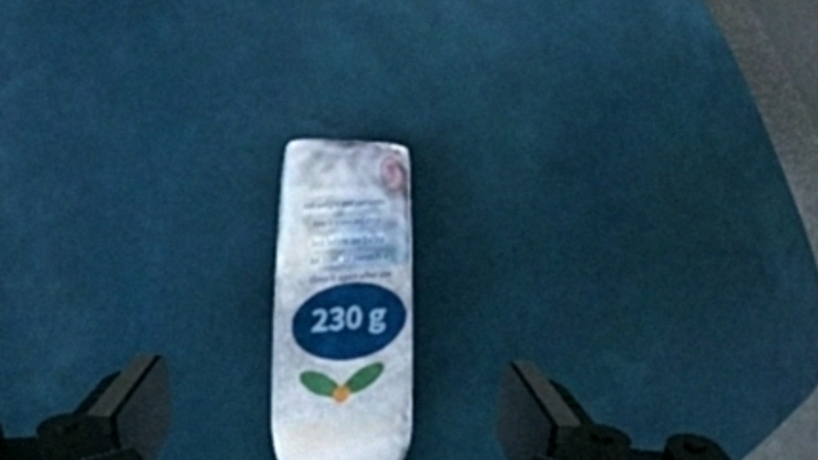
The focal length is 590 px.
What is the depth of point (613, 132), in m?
0.258
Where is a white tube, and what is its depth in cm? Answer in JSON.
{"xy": [344, 403], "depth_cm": 18.5}
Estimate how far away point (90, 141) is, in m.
0.233
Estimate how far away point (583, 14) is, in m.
0.266
